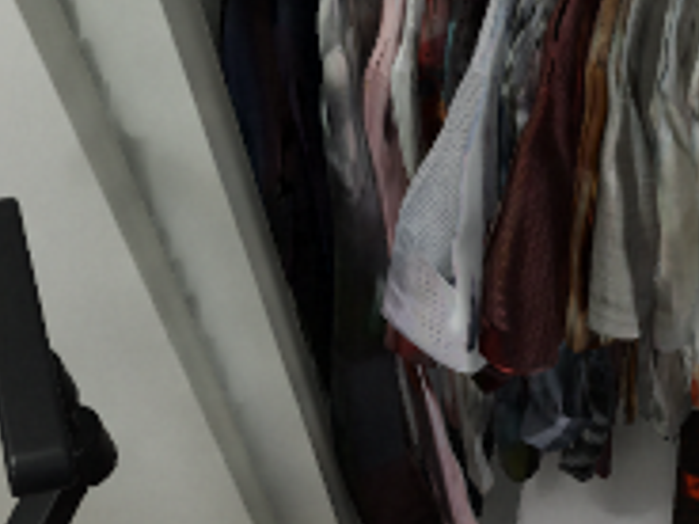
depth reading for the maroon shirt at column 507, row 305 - 39.0 inches
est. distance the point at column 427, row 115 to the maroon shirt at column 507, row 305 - 5.7 inches
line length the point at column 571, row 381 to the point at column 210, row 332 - 12.8 inches
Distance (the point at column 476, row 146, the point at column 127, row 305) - 10.7 inches
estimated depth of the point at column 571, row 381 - 47.4 inches
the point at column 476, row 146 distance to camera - 37.6 inches
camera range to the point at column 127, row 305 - 38.9 inches
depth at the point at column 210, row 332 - 42.6 inches
